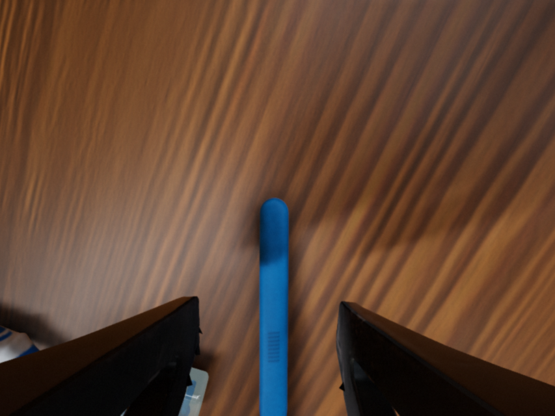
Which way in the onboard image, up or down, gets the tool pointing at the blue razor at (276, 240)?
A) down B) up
B)
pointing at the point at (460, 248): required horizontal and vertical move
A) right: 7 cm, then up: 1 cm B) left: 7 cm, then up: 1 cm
A)
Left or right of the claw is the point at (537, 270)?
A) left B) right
B)
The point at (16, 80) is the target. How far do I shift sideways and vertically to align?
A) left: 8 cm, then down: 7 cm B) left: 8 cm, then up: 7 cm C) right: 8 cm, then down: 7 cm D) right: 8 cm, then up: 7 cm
B)
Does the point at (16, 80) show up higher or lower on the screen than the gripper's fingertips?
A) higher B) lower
A)
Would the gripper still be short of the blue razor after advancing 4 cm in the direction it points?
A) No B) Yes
A)
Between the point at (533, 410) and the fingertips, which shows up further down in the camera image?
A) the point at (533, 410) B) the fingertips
A)
